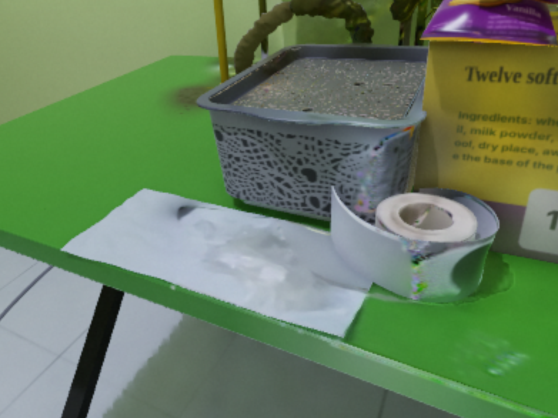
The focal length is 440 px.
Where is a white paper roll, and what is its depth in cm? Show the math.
Location: (416, 230)
Endpoints: (333, 244), (490, 246)
Size in pixels = √((490 - 333)² + (246 - 244)²) = 157 px
True size ≈ 10.7 cm
Distance = focal length · true size / size in pixels = 440 · 10.7 / 157 = 30.0 cm
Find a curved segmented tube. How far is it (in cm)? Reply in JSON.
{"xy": [363, 27], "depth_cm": 60.1}
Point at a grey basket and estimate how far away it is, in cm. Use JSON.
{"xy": [284, 80], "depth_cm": 46.8}
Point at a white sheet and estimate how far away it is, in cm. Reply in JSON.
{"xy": [164, 244], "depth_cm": 37.7}
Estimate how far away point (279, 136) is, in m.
0.35
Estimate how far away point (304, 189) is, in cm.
36.8
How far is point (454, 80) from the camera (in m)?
0.30
